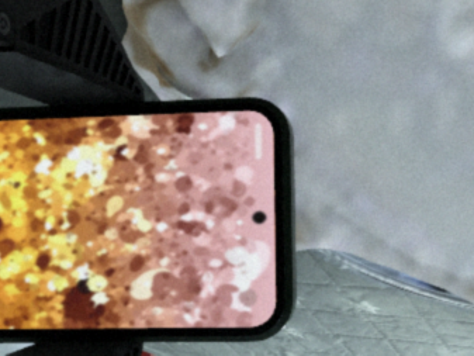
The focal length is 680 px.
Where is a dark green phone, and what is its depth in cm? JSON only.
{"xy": [138, 268], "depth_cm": 18.7}
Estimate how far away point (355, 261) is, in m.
0.48
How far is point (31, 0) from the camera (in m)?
0.14
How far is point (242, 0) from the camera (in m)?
0.28
